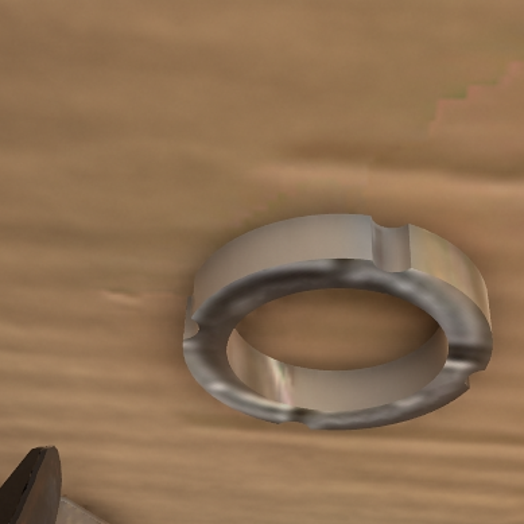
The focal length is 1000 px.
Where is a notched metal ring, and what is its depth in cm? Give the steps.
Location: (232, 287)
Endpoints: (184, 321), (490, 321)
Apparent span = 490 - 184 = 306 px
True span ≈ 3.8 cm
Depth = focal length × true span / apparent span = 1000 × 3.8 / 306 = 12.4 cm
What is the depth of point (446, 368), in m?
0.128
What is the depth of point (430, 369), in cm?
13.2
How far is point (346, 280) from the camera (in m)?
0.114
